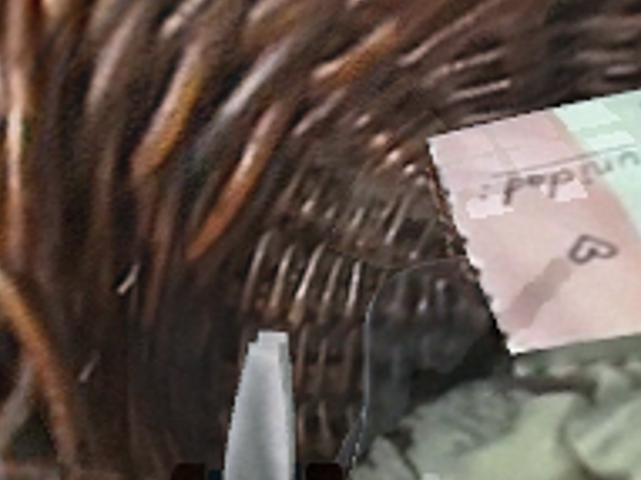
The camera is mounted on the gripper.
In this image, the depth of point (5,317) is roughly 7.3 inches.
The camera is separated from point (166,317) by 8.4 inches.
The depth at point (364,189) is 8.6 inches.
